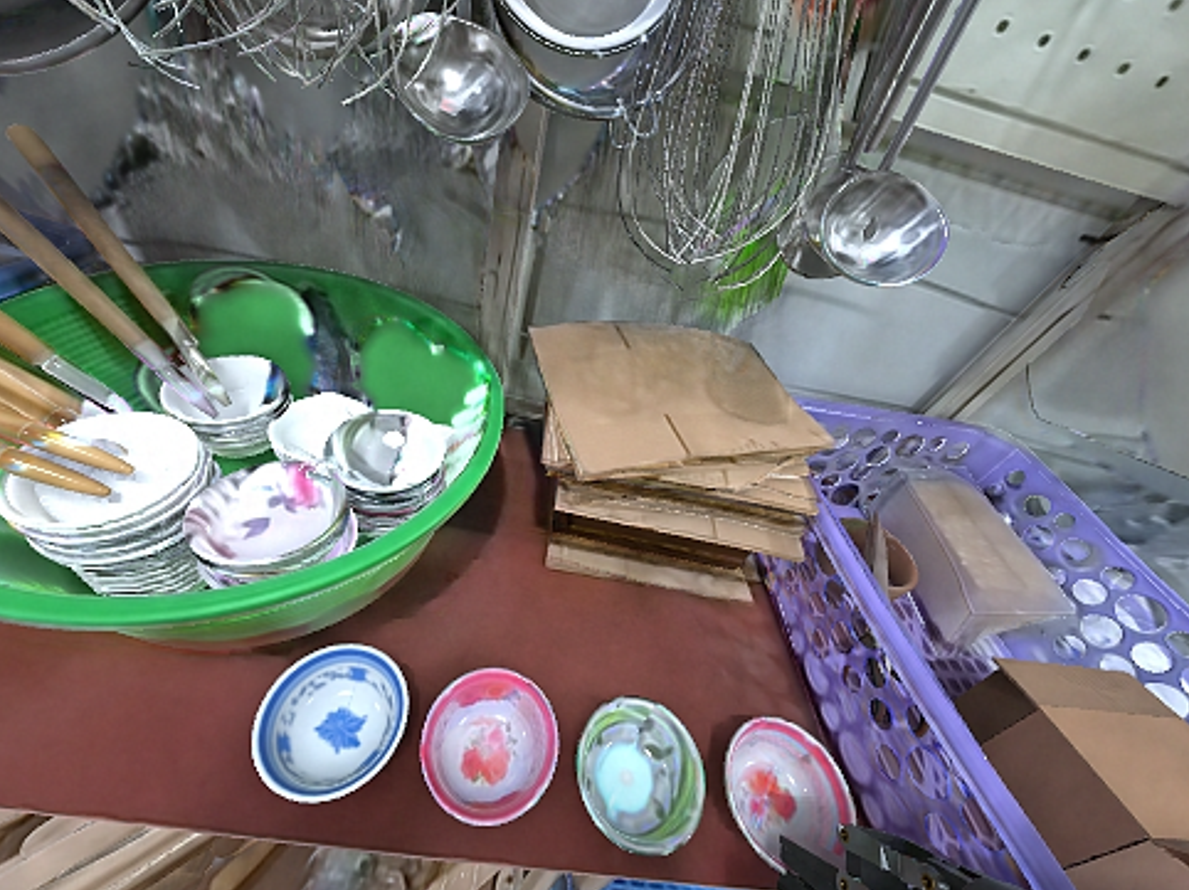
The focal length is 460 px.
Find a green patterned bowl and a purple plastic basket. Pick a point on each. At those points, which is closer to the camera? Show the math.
Green patterned bowl: pixel (627, 797), depth ~ 31.0 cm
Purple plastic basket: pixel (918, 780), depth ~ 36.0 cm
Comparison: 31.0 < 36.0
Closer to the camera: green patterned bowl
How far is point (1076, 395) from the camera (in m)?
0.478
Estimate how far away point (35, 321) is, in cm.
32.2
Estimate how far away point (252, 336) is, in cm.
43.1
